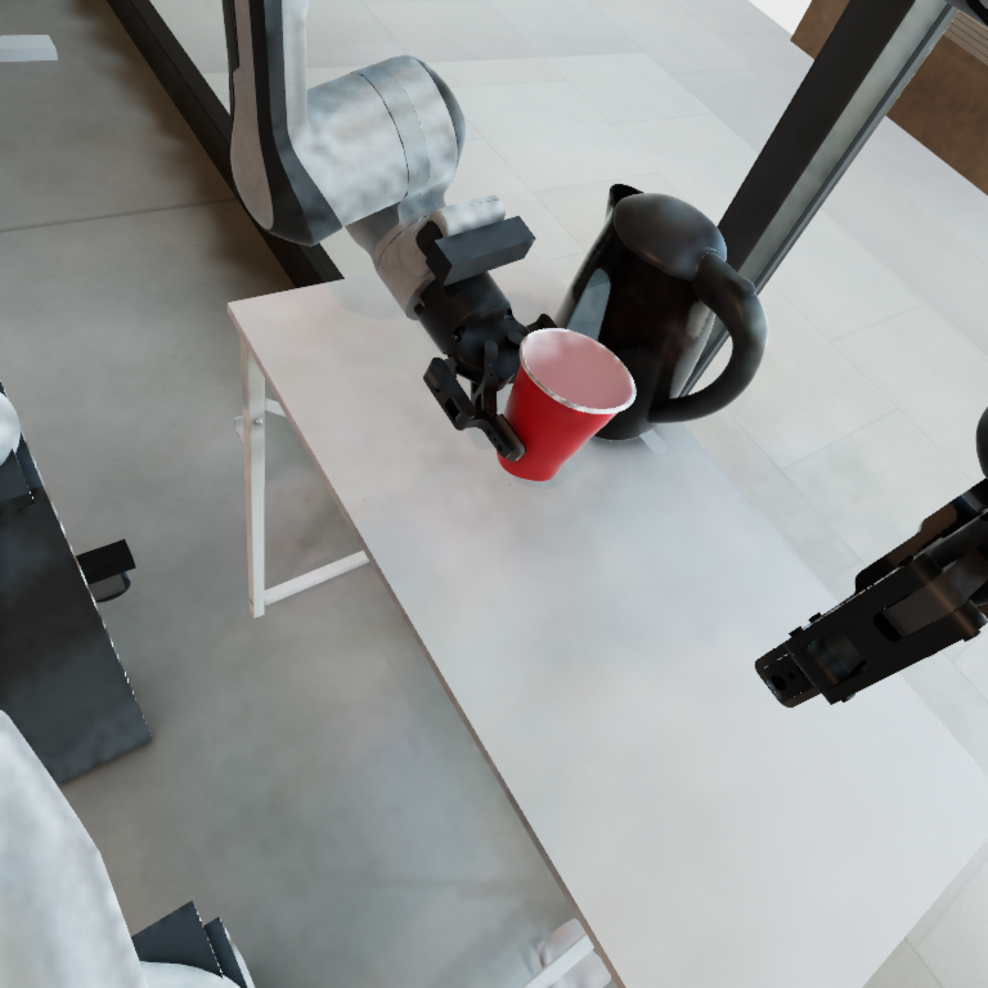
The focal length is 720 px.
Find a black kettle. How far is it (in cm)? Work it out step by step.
Position in the image: (631, 287)
Endpoints: (612, 441), (710, 220)
Size in pixels = √((710 - 612)² + (441 - 220)²) = 242 px
Physical size ≈ 23.0 cm
Distance = focal length · physical size / size in pixels = 720 · 23.0 / 242 = 68.4 cm
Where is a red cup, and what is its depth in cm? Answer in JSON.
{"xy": [552, 421], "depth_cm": 55.9}
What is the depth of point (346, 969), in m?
1.066
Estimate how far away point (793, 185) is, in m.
0.686
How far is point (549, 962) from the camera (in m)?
1.089
